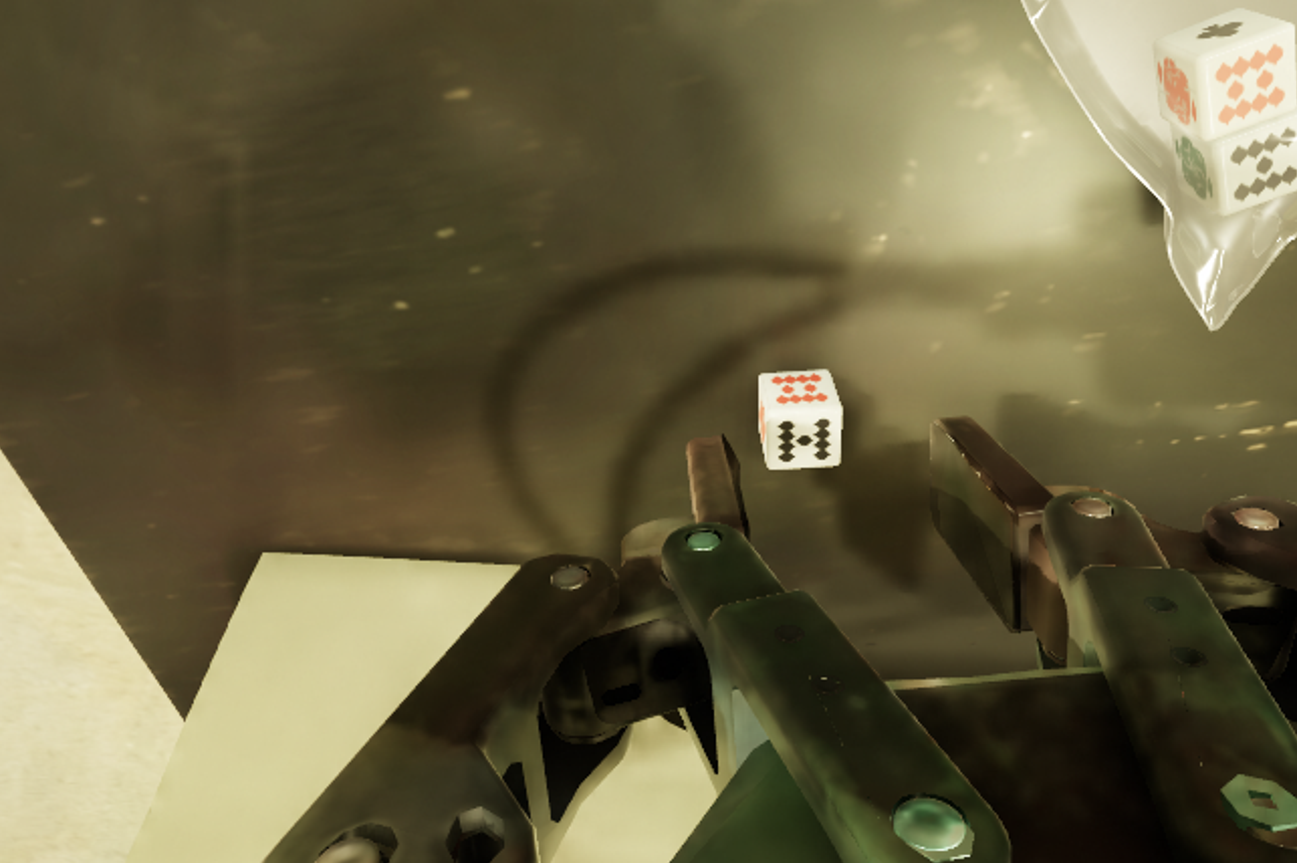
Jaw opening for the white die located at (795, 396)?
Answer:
Something like 1.8 cm.
